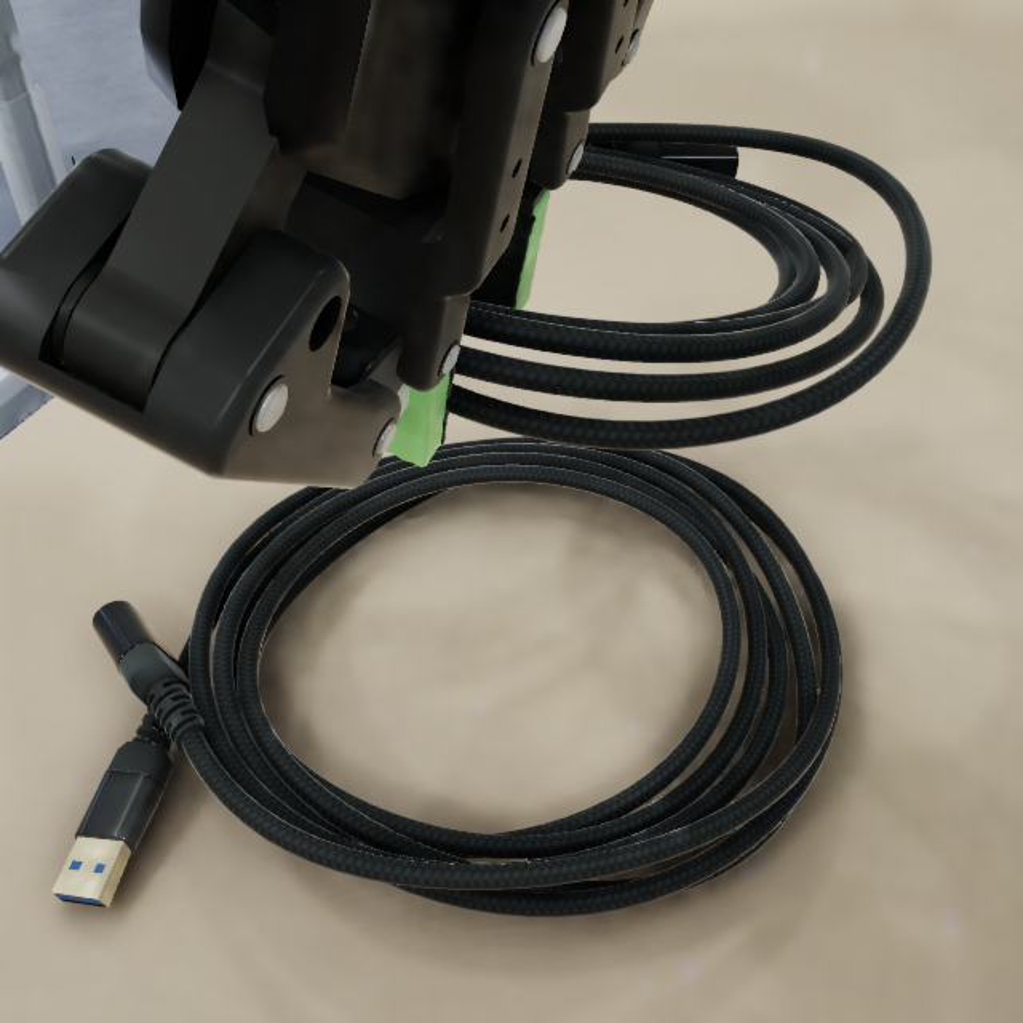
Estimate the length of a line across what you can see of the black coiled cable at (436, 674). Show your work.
Real size ≈ 16.0 cm
Endpoints: (117, 667), (842, 684)
Size in pixels = √((842 - 117)² + (684 - 667)²) = 725 px
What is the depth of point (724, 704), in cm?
26.0
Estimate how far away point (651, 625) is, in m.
0.30
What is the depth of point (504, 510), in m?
0.33
